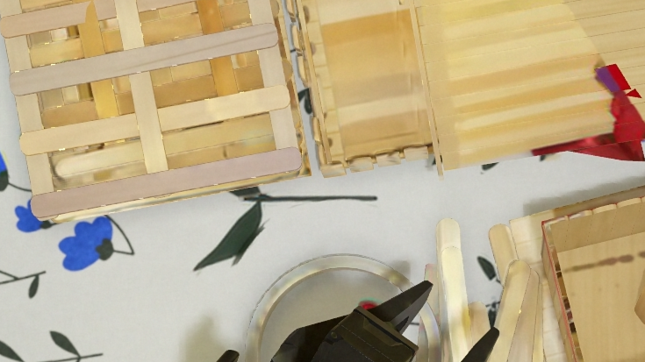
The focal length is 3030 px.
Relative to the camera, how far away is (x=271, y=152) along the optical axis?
4.109 ft

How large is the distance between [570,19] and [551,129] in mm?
47

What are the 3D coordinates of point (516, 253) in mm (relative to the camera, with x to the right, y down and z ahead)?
(80, 30, 1255)

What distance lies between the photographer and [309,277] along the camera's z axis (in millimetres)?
1256

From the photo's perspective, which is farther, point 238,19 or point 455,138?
point 238,19

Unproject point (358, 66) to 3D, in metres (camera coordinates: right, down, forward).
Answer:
(0.015, -0.048, 1.266)

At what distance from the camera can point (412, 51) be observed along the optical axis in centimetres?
126.5

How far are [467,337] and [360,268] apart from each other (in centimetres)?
5.2

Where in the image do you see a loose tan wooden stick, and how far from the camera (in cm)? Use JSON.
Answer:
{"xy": [642, 309], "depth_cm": 123.5}

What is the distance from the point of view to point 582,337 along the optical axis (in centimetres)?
124.4

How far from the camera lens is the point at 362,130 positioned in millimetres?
1262

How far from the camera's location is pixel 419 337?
4.110 ft

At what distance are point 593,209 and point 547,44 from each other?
68 mm

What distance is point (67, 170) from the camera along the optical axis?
126.0 centimetres

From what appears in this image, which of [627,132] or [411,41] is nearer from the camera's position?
[627,132]

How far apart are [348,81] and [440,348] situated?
0.12 m

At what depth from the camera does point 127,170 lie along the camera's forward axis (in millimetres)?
1260

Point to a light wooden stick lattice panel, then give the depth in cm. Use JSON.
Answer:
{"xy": [10, 6], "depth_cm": 127.0}

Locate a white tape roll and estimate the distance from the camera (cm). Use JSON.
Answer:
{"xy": [391, 274], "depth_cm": 124.6}

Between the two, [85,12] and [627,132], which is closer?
[627,132]
